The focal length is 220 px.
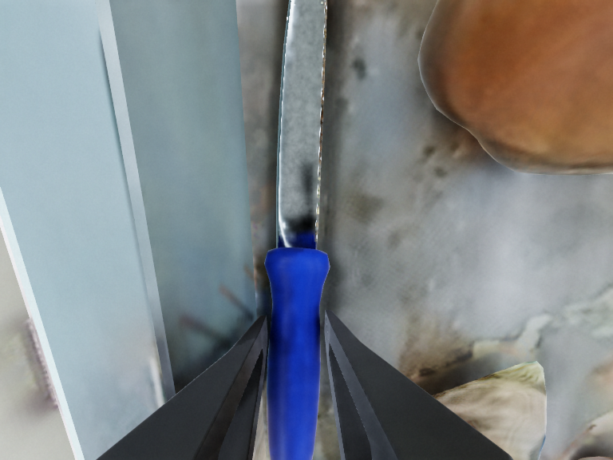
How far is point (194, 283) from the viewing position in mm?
71

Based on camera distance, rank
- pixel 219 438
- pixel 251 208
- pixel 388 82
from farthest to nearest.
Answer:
pixel 251 208
pixel 388 82
pixel 219 438

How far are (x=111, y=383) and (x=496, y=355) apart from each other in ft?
0.528

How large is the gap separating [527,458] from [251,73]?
225 millimetres

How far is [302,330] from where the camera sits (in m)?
0.101

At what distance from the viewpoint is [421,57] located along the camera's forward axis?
0.069 m

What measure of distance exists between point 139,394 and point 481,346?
145 millimetres

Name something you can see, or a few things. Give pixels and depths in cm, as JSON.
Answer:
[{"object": "blue handled knife", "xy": [290, 362], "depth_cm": 10.4}]

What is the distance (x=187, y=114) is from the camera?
0.218ft

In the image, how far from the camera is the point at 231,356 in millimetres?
70

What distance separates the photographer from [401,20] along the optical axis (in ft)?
0.285

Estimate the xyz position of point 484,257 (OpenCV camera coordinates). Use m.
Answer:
(0.082, 0.013, 0.100)

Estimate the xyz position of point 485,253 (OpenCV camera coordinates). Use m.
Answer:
(0.083, 0.011, 0.100)

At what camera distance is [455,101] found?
0.067 metres

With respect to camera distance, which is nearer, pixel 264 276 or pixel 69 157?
pixel 69 157

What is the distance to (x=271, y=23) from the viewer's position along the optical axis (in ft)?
0.309

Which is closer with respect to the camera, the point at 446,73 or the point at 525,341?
the point at 446,73

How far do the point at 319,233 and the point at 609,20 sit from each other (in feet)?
0.309
